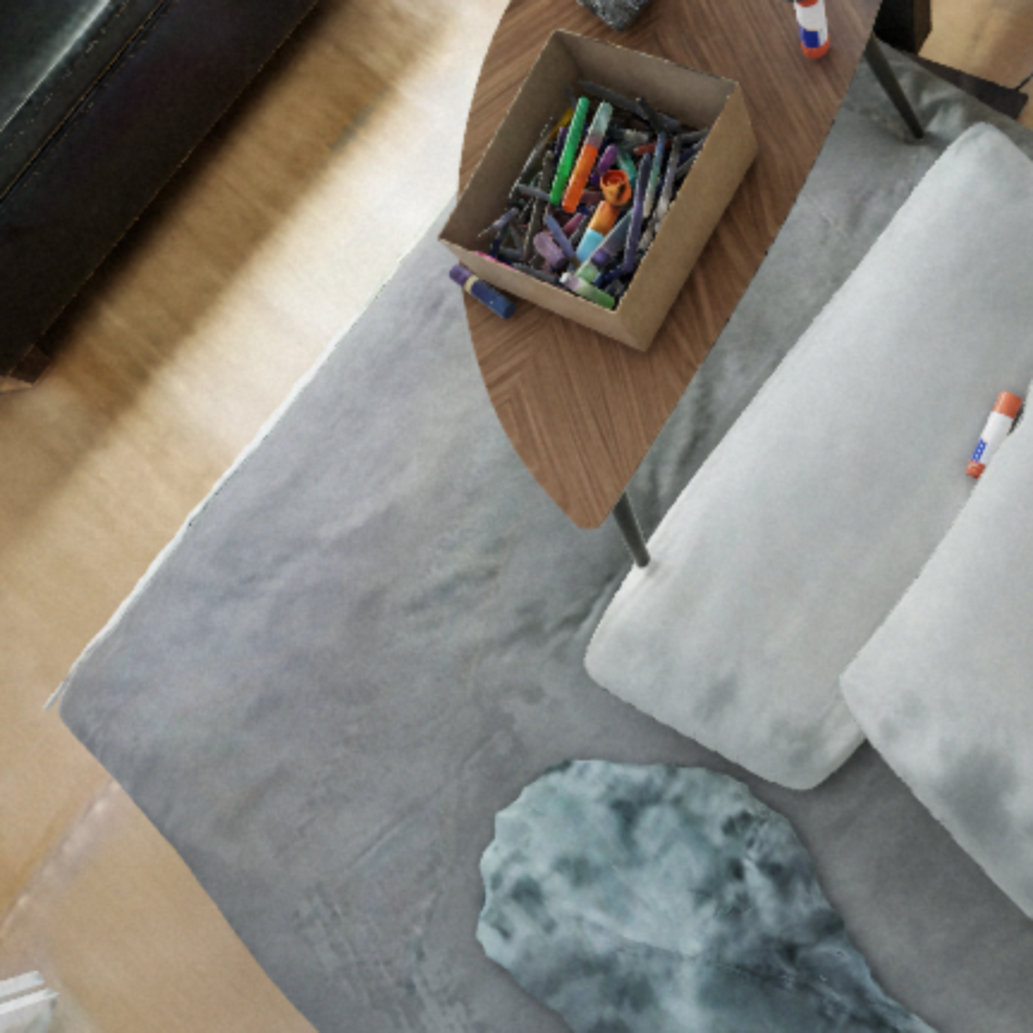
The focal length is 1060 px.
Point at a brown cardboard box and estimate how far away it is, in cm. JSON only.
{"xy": [496, 185], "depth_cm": 103.4}
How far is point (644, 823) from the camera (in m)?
1.40
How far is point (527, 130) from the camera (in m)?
1.04
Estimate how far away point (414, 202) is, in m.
2.26
